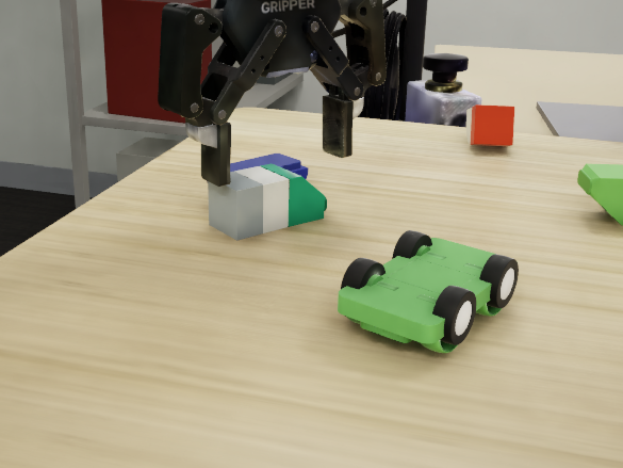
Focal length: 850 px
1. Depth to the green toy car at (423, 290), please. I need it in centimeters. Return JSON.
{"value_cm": 40.5}
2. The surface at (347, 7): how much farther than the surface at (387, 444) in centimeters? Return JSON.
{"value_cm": 19.4}
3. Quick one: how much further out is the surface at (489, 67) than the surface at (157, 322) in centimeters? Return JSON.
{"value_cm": 118.1}
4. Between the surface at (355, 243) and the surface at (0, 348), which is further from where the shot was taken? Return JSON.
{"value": "surface at (355, 243)"}
